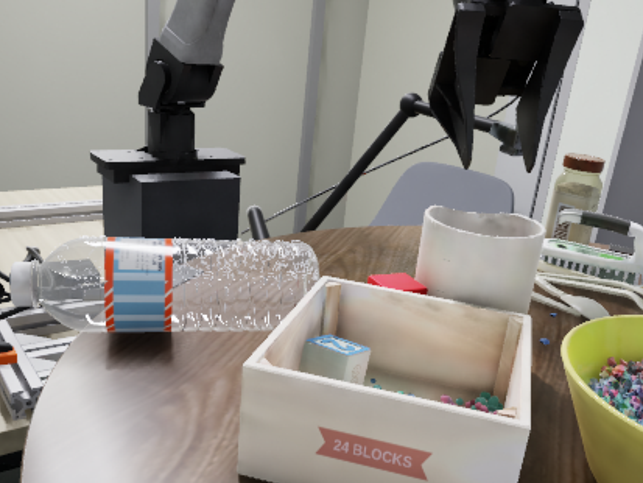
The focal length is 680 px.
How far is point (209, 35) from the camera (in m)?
0.82
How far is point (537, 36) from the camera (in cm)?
54.9
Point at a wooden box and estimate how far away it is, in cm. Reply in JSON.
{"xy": [402, 466], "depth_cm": 30.9}
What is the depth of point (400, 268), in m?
0.65
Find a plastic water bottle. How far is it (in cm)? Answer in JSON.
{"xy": [214, 289], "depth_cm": 44.2}
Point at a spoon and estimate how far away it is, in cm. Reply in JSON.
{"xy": [581, 304], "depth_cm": 58.3}
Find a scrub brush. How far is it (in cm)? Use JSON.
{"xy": [584, 256], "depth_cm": 66.2}
